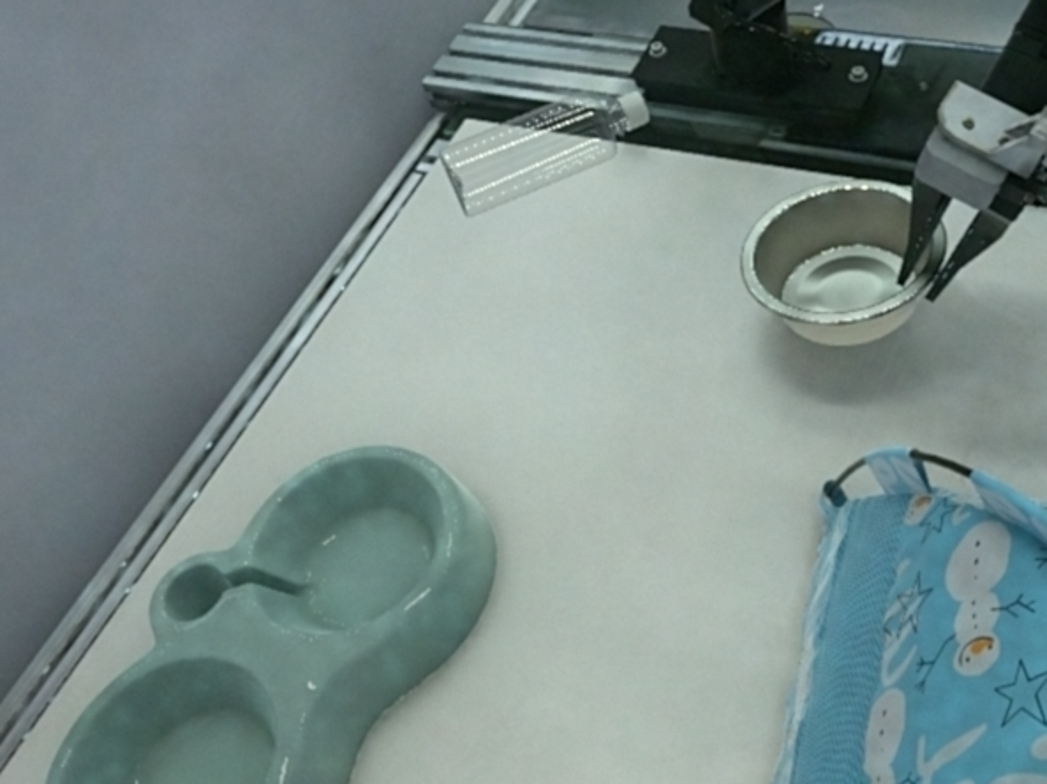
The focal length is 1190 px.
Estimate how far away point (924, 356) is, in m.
0.791
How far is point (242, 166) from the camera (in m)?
0.896
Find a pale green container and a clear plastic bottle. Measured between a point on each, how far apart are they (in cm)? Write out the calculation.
Pale green container: pixel (221, 767), depth ≈ 68.9 cm
Clear plastic bottle: pixel (589, 136), depth ≈ 92.4 cm
Offset in the image plane ≈ 45.5 cm
Depth offset = 92.4 - 68.9 = 23.5 cm
Total distance = sqrt(offset in the image plane^2 + depth offset^2) = sqrt(45.5^2 + 23.5^2) = 51.2 cm
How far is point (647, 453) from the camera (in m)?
0.782
